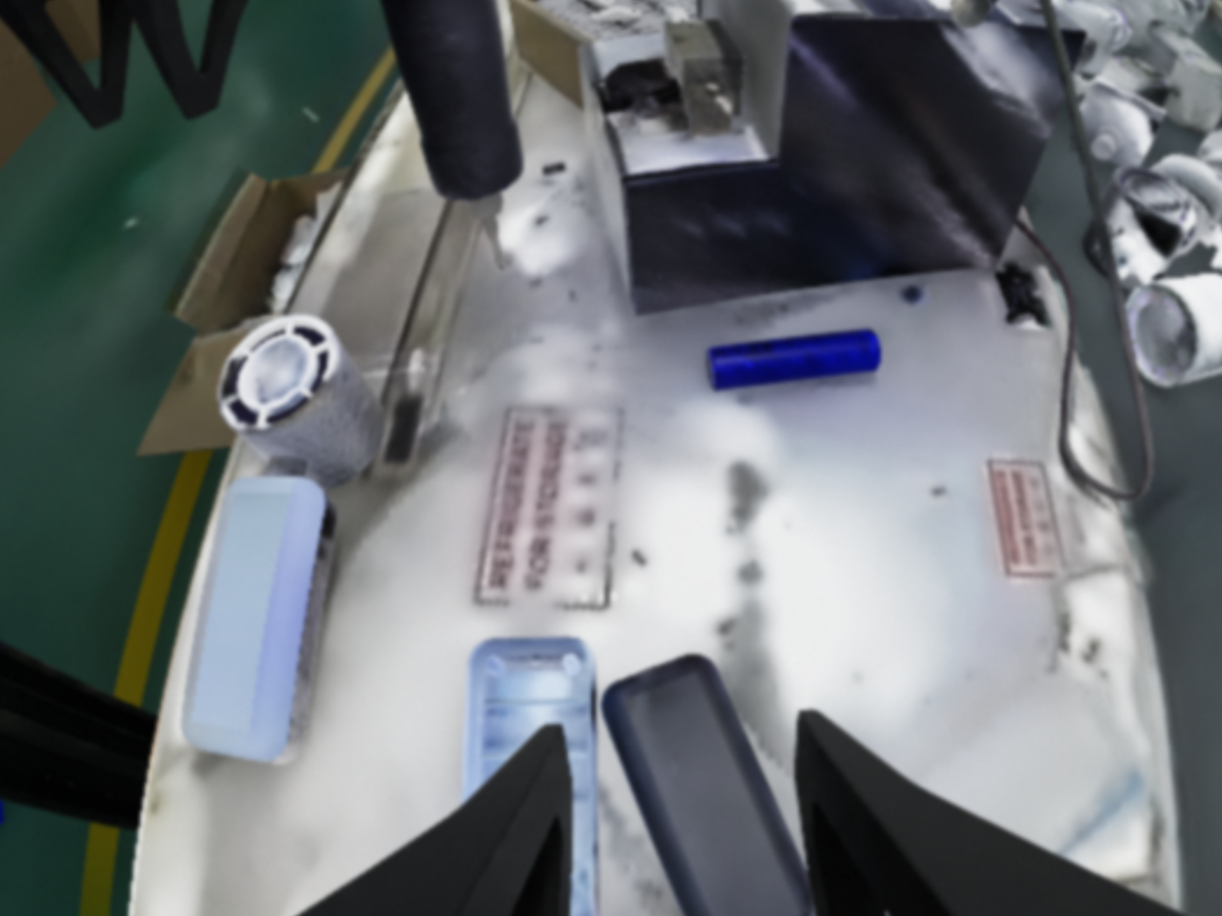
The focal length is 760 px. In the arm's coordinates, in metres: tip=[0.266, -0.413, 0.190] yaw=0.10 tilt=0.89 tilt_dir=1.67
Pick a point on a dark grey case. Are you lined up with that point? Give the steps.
Dark grey case: at (713, 872)
Where the gripper would land, going straight down: (683, 812)
Offset right in the image ≈ 0.008 m
Offset up in the image ≈ -0.019 m
Image right, in the arm's axes = (cos(yaw), sin(yaw)) = (cos(0.10), sin(0.10)) = (0.995, 0.100)
Image up, in the arm's axes = (-sin(yaw), cos(yaw)) = (-0.100, 0.995)
Move = offset right × image right + offset up × image up = 0.008 × (0.995, 0.100) + (-0.019) × (-0.100, 0.995) = (0.010, -0.018) m
Goal = tip + move = (0.266, -0.413) + (0.010, -0.018) = (0.276, -0.431) m
Length of the move = √(0.010² + (-0.018)²) = 0.021 m
Lined up (within 0.02 m)? 0.021 ≥ 0.02, so no
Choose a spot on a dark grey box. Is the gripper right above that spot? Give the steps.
Dark grey box: at (807, 150)
Where the gripper would land, going straight down: (683, 812)
Offset right in the image ≈ 0.061 m
Offset up in the image ≈ 0.220 m
Image right, in the arm's axes = (cos(yaw), sin(yaw)) = (cos(0.10), sin(0.10)) = (0.995, 0.100)
Image up, in the arm's axes = (-sin(yaw), cos(yaw)) = (-0.100, 0.995)
Move = offset right × image right + offset up × image up = 0.061 × (0.995, 0.100) + 0.220 × (-0.100, 0.995) = (0.039, 0.225) m
Goal = tip + move = (0.266, -0.413) + (0.039, 0.225) = (0.305, -0.188) m
Length of the move = √(0.039² + 0.225²) = 0.228 m
Lined up (within 0.02 m)? 0.228 ≥ 0.02, so no
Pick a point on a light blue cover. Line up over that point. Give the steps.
Light blue cover: at (265, 512)
Where the gripper would land, going straight down: (683, 812)
Offset right in the image ≈ -0.144 m
Offset up in the image ≈ 0.102 m
Image right, in the arm's axes = (cos(yaw), sin(yaw)) = (cos(0.10), sin(0.10)) = (0.995, 0.100)
Image up, in the arm's axes = (-sin(yaw), cos(yaw)) = (-0.100, 0.995)
Move = offset right × image right + offset up × image up = -0.144 × (0.995, 0.100) + 0.102 × (-0.100, 0.995) = (-0.153, 0.087) m
Goal = tip + move = (0.266, -0.413) + (-0.153, 0.087) = (0.113, -0.326) m
Length of the move = √((-0.153)² + 0.087²) = 0.176 m
Lined up to begin with (within 0.02 m)? 0.176 ≥ 0.02, so no
